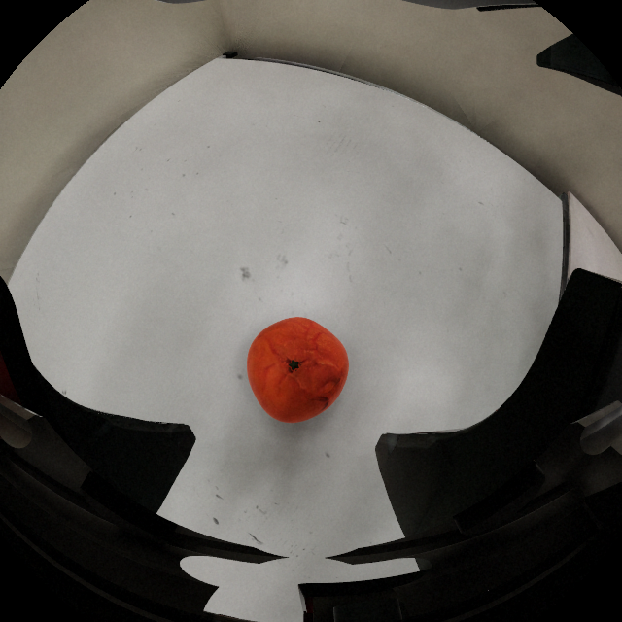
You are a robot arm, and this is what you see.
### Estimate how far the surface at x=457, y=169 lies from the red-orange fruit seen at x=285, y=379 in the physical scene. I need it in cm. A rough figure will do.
roughly 31cm

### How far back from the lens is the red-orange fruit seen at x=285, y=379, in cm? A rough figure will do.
roughly 14cm

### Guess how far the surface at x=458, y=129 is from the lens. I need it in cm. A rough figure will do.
roughly 28cm

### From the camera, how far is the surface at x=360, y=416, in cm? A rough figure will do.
roughly 19cm

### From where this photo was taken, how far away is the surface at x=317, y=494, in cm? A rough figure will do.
roughly 18cm

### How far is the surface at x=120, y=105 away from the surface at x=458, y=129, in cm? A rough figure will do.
roughly 57cm

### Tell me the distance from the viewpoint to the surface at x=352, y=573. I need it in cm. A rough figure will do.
roughly 16cm

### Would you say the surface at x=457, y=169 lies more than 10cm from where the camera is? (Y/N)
Y

